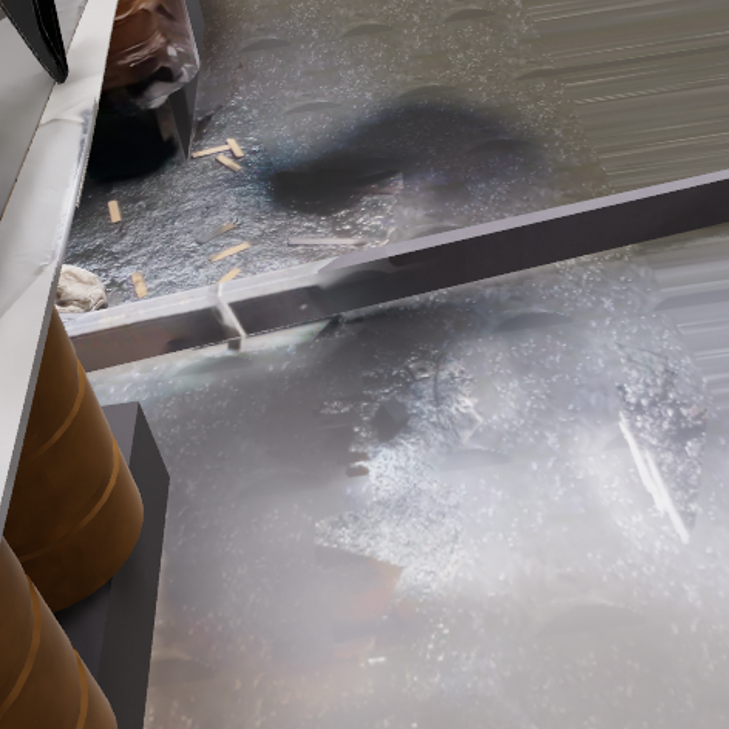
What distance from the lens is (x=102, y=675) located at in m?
0.76

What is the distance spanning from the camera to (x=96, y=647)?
76.5 cm

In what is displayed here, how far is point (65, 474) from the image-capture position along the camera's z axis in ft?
2.38

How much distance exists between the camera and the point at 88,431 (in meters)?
0.74

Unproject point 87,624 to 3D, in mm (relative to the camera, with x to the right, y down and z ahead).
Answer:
(-234, 216, 782)

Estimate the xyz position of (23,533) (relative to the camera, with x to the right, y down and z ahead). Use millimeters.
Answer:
(-264, 129, 722)

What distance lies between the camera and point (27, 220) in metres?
0.44

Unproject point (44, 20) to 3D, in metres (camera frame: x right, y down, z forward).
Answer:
(-0.164, -0.173, 0.480)

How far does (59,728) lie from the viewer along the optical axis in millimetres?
600

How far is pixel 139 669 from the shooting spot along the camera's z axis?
33.62 inches

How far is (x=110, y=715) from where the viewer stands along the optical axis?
695 millimetres

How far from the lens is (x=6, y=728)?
0.55 meters
